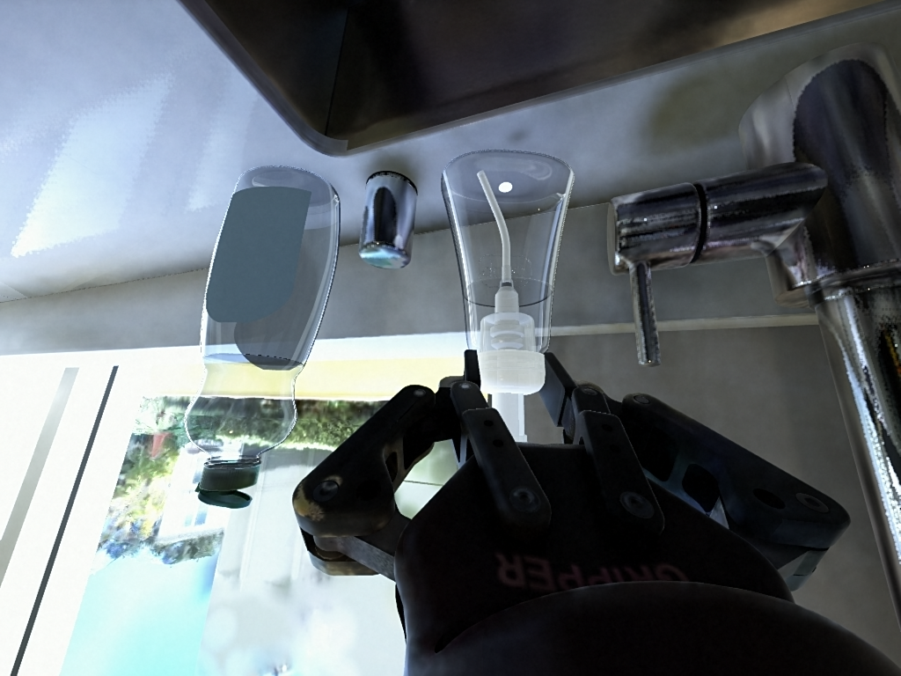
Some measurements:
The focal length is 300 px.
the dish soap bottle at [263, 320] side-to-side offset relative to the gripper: Left by 5.8 inches.
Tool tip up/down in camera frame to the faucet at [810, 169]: Up.
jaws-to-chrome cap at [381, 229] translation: Left by 3.2 inches, up by 2.8 inches, forward by 2.7 inches.
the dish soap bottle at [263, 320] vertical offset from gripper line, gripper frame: Up by 0.7 inches.
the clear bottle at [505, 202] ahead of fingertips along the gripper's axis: 0.9 inches.
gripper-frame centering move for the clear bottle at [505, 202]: Left by 0.1 inches, up by 3.3 inches.
